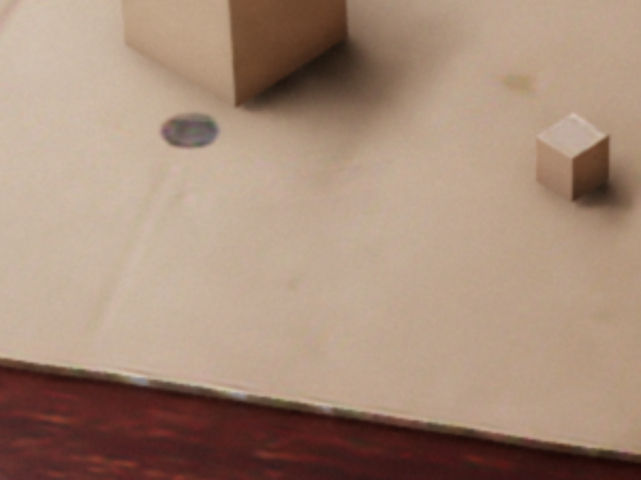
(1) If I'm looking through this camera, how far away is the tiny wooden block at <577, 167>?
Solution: 117.0 centimetres.
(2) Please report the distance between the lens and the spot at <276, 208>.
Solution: 118.2 centimetres.
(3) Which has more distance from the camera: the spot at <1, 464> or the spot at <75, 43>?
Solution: The spot at <75, 43>.
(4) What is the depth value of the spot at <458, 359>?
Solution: 111.7 centimetres.
